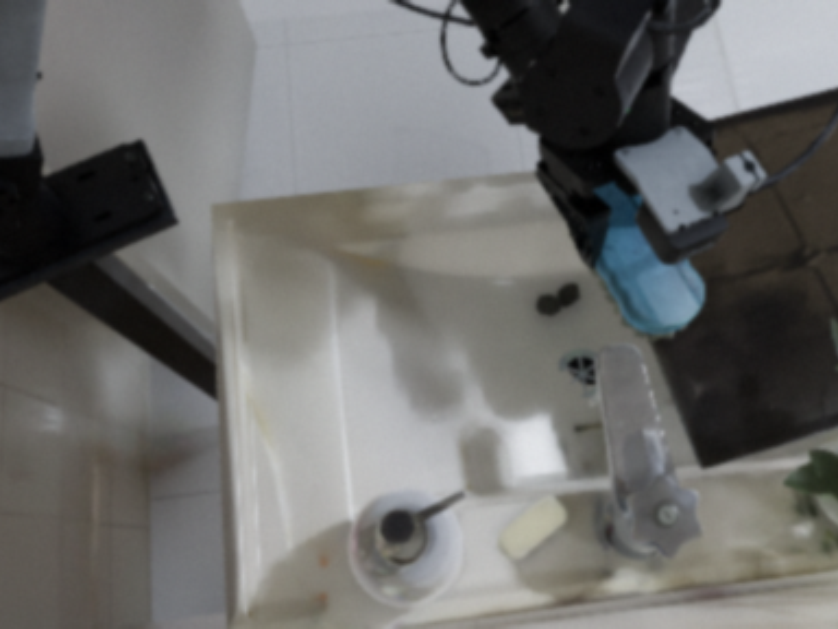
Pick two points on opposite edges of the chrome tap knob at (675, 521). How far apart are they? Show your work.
Actual span ≈ 5.0 cm
Endpoints: (626, 497), (702, 534)
Apparent span = √((702 − 626)² + (534 − 497)²) = 85 px
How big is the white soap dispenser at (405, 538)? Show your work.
Actual span ≈ 7.2 cm
Endpoints: (403, 606), (408, 487)
Apparent span = √((408 − 403)² + (606 − 487)²) = 119 px
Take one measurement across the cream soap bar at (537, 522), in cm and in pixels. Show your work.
Actual span ≈ 5.2 cm
Endpoints: (504, 550), (560, 504)
Apparent span = √((560 − 504)² + (550 − 504)²) = 72 px
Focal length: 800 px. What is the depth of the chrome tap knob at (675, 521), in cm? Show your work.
Distance = focal length × actual span ÷ apparent span = 800 × 5.0 ÷ 85 = 47.1 cm
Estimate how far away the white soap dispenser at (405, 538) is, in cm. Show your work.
Distance = focal length × actual span ÷ apparent span = 800 × 7.2 ÷ 119 = 48.4 cm
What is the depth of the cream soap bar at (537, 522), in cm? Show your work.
Distance = focal length × actual span ÷ apparent span = 800 × 5.2 ÷ 72 = 57.8 cm
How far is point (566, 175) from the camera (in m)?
0.521
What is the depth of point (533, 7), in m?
0.561
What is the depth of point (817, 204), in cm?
65.2
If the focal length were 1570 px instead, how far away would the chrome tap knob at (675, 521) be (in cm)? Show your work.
Distance = focal length × actual span ÷ apparent span = 1570 × 5.0 ÷ 85 = 92.4 cm
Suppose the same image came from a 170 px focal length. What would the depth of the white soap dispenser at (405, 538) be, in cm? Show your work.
Distance = focal length × actual span ÷ apparent span = 170 × 7.2 ÷ 119 = 10.3 cm
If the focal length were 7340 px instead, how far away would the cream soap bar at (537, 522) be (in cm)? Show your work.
Distance = focal length × actual span ÷ apparent span = 7340 × 5.2 ÷ 72 = 530.1 cm
